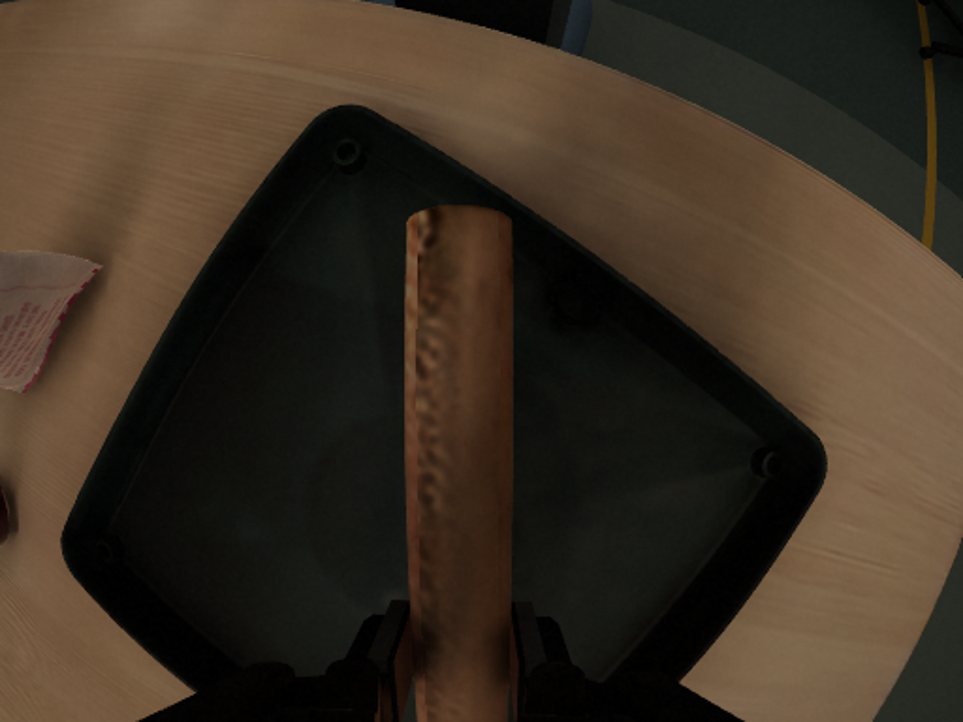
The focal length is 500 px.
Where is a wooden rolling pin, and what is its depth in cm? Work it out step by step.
Position in the image: (465, 386)
Endpoints: (404, 463), (513, 463)
Size in pixels = 513 - 404 = 109 px
True size: about 2.7 cm
Distance = focal length * true size / size in pixels = 500 * 2.7 / 109 = 12.4 cm
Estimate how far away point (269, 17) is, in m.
0.223
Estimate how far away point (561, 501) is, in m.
0.212
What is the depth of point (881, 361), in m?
0.218
